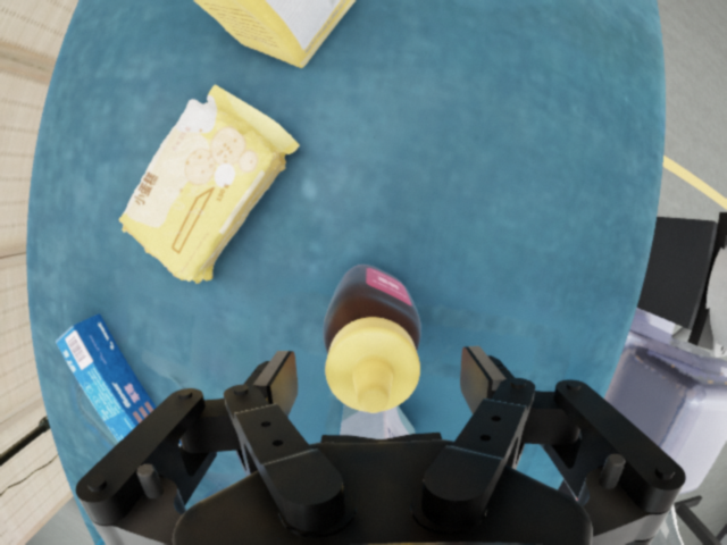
Looking at this photo, is the long blue box at pixel 91,335 or the yellow snack pack at pixel 214,141 farther from where the picture was taken?
The long blue box
Pick the nearer of pixel 39,101 and pixel 105,409.
Pixel 105,409
Which object lies further away from the lens, pixel 365,340 or pixel 102,340?
Pixel 102,340
